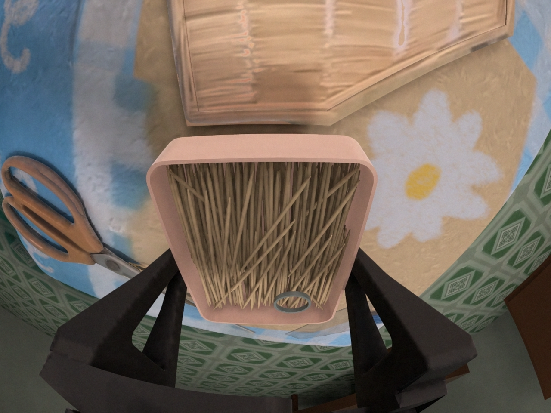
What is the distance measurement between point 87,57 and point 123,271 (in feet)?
0.58

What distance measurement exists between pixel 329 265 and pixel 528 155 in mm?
200

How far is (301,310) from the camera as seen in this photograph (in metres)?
0.14

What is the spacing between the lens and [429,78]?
0.367 feet

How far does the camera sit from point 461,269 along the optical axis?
1166 millimetres

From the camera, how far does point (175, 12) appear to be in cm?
8.6

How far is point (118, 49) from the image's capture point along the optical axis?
0.327ft

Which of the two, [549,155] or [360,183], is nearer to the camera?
[360,183]

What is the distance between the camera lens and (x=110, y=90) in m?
0.11

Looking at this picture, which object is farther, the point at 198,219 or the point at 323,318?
the point at 323,318

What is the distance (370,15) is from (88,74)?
5.97 inches

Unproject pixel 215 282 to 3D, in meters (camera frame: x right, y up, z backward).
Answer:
(-0.031, -0.039, -0.125)

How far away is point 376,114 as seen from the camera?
127 millimetres

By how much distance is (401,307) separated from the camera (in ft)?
0.23

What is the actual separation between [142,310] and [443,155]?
7.21 inches

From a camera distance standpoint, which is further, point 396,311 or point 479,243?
point 479,243

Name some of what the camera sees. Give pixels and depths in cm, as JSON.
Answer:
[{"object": "orange-handled scissors", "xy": [87, 240], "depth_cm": 16.8}]

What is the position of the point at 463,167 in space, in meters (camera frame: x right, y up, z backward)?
(0.133, 0.027, -0.146)
